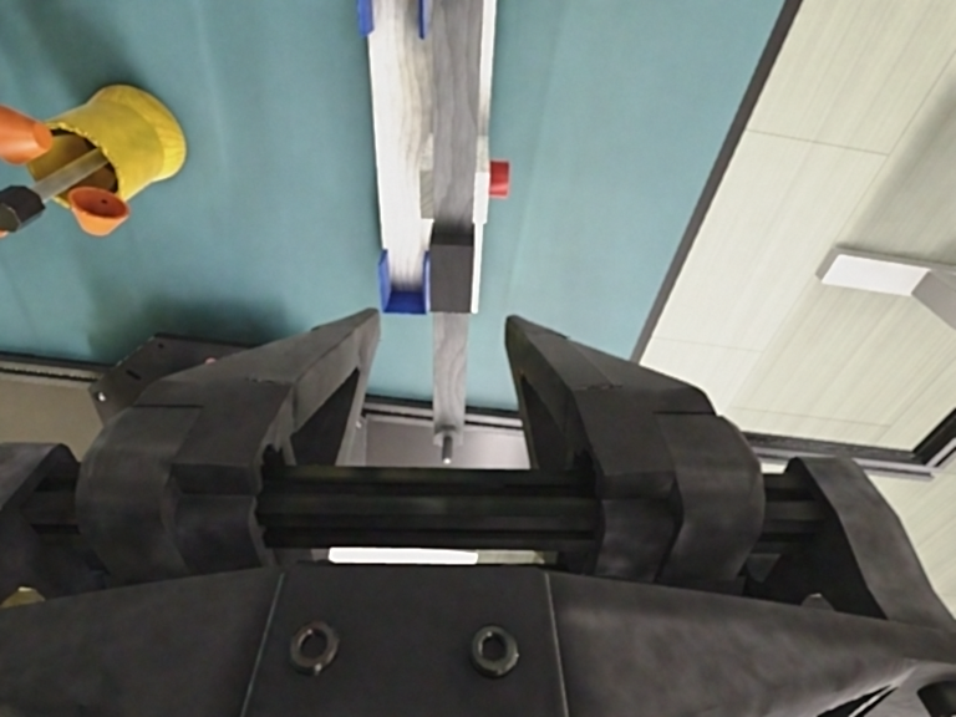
How far to go forward till I'm level with the rotor @ (15, 212)? Reply in plain English. The rotor @ (15, 212) lies ahead of the gripper tips, along the gripper axis, by 0.07 m.
How much do the fingers need to go left or right to get in line with the rotor @ (15, 212)? Reply in plain English. The side offset from the fingertips to the rotor @ (15, 212) works out to 0.18 m left.
Along the direction of approach, how far does the spot at (501, 115) lie ahead of the tips? Reply in plain English. The approach depth from the fingertips to the spot at (501, 115) is about 0.18 m.
